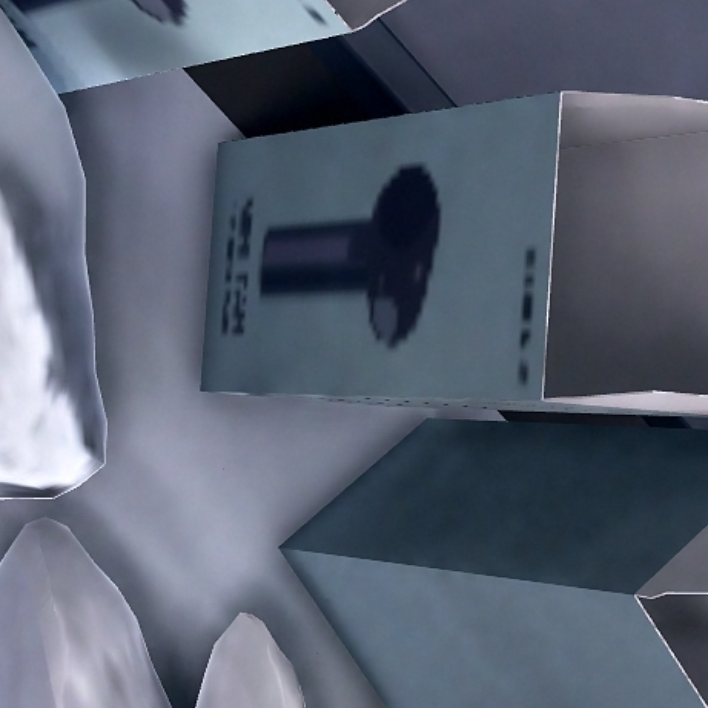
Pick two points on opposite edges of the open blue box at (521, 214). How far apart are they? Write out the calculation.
Physical size ≈ 7.1 cm
Opposite edges: (515, 409), (526, 96)
Size in the image = √((526 - 515)² + (409 - 96)²) = 313 px
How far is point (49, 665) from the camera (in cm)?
71.8
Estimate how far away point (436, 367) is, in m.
0.680
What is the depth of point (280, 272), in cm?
75.9
